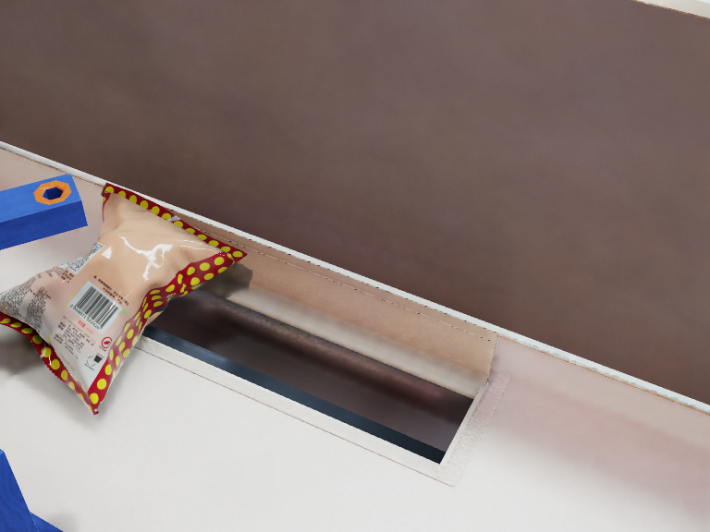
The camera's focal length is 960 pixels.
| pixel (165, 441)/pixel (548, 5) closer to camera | Pixel (548, 5). |
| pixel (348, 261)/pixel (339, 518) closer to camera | Pixel (339, 518). |
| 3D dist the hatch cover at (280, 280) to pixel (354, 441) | 6.6 in. |
